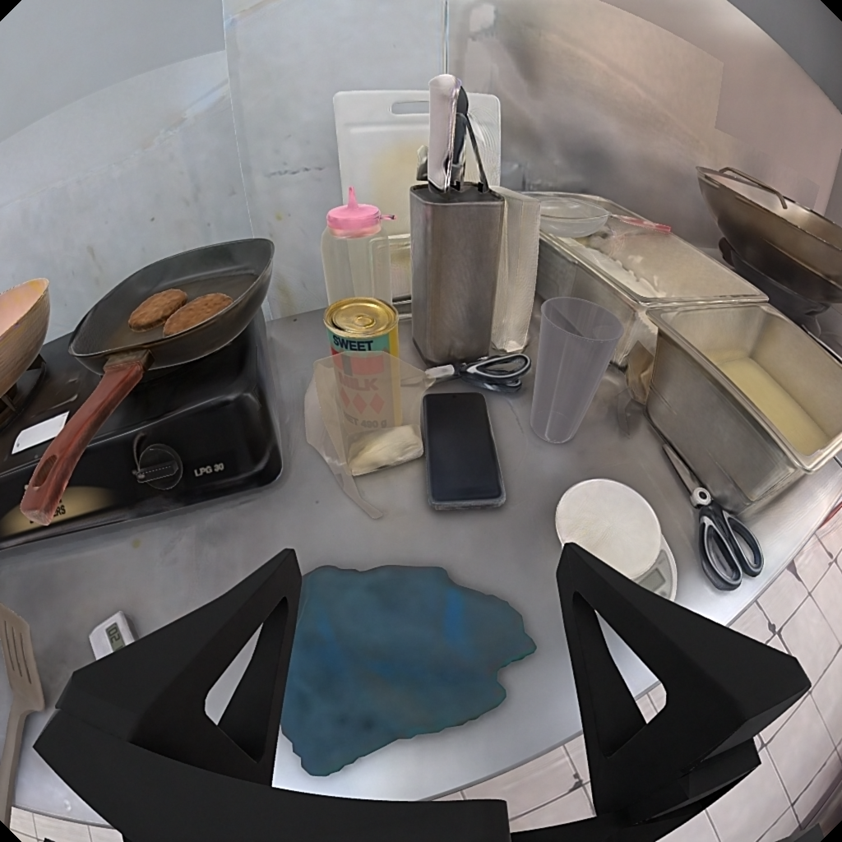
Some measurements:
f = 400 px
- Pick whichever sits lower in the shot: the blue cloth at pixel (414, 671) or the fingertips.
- The blue cloth at pixel (414, 671).
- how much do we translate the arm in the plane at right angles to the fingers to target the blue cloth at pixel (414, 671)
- Left: 0.7 cm / down: 18.8 cm.
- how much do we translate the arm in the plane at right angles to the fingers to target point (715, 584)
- Right: 29.2 cm / down: 18.8 cm.
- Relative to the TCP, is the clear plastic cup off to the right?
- Yes.
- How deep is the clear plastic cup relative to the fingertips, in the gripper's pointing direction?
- About 27.2 cm.
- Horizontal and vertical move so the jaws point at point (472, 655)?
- Right: 3.7 cm / down: 18.6 cm.
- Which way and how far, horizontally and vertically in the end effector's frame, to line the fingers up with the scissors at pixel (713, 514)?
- Right: 32.0 cm / down: 15.6 cm.
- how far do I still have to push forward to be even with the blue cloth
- About 6.8 cm.
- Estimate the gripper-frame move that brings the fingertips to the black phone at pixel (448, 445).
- Right: 2.8 cm / down: 12.1 cm / forward: 29.4 cm.
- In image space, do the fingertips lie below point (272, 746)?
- No.
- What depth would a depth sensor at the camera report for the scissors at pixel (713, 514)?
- About 35.0 cm.
